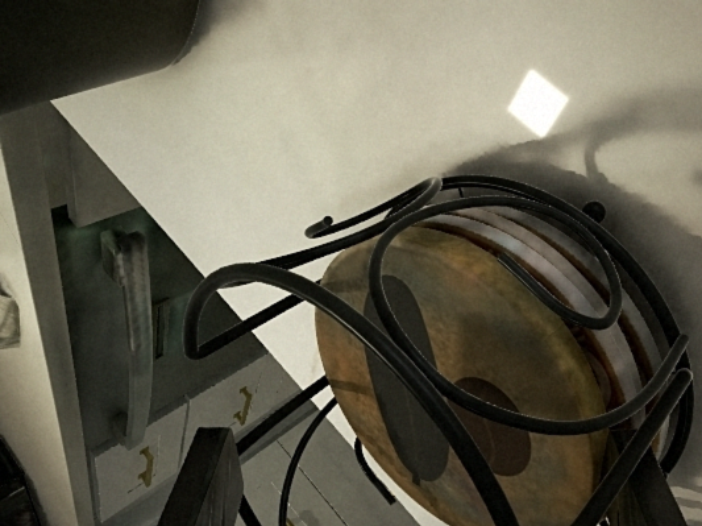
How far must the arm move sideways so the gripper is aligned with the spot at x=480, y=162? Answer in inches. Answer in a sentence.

The lateral offset of the spot at x=480, y=162 from the gripper fingertips is 0.7 inches right.

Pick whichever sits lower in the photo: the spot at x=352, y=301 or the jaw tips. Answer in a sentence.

In the photo, the jaw tips appear lower than the spot at x=352, y=301.

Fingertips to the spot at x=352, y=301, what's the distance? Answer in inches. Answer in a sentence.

The spot at x=352, y=301 is located 1.6 inches from the end effector's fingertips.

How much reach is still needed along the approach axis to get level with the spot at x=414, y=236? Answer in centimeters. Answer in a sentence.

The forward distance from the fingertips along the gripper's axis to the spot at x=414, y=236 is 2.1 centimeters.

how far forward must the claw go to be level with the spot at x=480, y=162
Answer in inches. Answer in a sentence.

In the pointing direction, the distance still to close between the jaws and the spot at x=480, y=162 is 2.0 inches.

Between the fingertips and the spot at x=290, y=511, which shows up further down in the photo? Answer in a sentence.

The spot at x=290, y=511 is further down in the photo.

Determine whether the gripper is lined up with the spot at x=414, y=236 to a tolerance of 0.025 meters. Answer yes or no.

no

